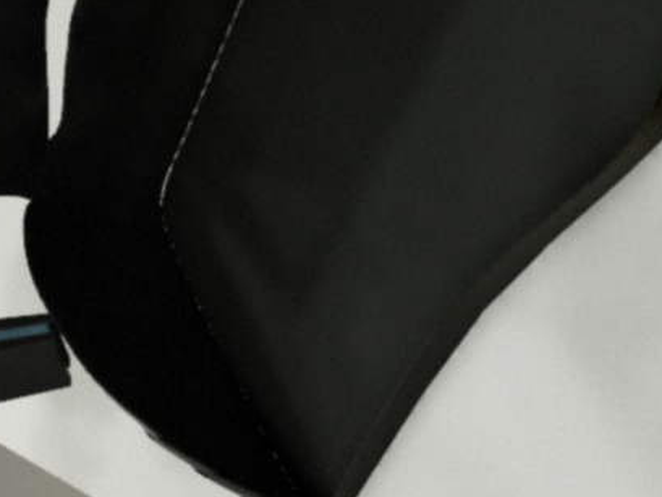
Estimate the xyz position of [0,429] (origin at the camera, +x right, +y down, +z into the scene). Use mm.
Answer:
(-191, 105, 658)

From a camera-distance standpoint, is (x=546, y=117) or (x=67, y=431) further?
(x=67, y=431)

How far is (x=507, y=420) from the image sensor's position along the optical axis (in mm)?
362

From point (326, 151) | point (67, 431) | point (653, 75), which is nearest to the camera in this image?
point (653, 75)

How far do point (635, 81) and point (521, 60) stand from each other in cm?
4.2

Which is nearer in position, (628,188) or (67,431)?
(628,188)

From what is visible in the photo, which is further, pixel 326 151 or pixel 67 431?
pixel 67 431

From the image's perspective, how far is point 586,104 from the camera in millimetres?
327

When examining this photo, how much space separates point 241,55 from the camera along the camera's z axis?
45.2 centimetres

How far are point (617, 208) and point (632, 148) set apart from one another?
27mm

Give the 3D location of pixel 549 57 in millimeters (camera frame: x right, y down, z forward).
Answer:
(66, -57, 336)

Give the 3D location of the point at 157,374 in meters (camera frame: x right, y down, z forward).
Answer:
(-0.069, 0.050, 0.452)

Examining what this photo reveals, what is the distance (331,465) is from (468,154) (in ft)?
0.455

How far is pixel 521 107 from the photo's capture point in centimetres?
34.6

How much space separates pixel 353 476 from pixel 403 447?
2.3cm

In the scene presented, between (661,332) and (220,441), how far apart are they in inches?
7.77

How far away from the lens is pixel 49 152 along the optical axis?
0.447 metres

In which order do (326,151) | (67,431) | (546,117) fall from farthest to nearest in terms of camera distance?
(67,431)
(326,151)
(546,117)

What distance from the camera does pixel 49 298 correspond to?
43.8cm

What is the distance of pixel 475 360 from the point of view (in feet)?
1.217

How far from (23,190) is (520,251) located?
0.217 metres

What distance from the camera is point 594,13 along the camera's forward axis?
0.323m

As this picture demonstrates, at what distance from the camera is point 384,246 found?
1.305ft
